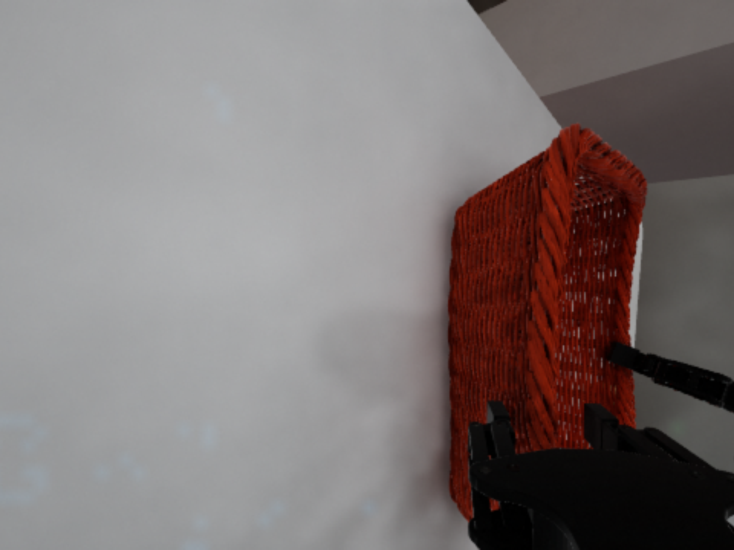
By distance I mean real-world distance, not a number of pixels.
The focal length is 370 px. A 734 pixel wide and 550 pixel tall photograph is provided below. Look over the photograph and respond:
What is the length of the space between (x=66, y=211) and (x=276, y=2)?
119 millimetres

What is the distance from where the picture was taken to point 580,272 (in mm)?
332

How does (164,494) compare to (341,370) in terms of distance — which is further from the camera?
(341,370)

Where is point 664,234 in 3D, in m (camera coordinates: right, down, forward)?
(0.675, -0.092, 0.783)

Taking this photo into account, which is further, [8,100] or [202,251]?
[202,251]

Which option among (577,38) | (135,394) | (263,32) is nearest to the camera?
(135,394)

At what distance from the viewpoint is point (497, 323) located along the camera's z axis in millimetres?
215

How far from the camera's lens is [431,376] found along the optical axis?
25.1cm

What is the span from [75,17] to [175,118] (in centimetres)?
3.5

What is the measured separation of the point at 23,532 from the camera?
11.9cm

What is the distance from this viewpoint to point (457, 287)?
0.248 m

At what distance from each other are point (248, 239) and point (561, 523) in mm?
147

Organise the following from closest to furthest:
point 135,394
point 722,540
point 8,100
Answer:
point 722,540 < point 8,100 < point 135,394

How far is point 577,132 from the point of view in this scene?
18.4 centimetres

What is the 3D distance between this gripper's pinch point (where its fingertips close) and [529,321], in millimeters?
52

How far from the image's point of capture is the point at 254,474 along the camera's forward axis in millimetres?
167

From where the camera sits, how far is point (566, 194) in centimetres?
17.8

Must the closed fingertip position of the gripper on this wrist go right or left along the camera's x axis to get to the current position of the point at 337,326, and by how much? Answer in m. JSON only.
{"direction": "left", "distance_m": 0.106}

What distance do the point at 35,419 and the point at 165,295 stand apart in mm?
48

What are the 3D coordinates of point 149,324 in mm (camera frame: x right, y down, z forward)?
(-75, 17, 139)

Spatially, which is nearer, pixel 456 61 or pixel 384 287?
pixel 384 287

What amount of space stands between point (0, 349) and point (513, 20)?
5.175 ft

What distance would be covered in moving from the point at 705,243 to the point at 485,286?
824 millimetres

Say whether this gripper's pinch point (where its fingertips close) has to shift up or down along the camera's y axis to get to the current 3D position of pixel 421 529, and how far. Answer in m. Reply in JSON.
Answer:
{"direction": "down", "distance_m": 0.096}

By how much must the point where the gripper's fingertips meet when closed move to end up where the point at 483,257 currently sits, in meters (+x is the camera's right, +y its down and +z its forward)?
(-0.019, -0.086, 0.040)

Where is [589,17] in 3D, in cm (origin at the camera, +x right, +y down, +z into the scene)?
(66.8, -77.0, 105.6)

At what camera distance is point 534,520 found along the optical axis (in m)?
0.108
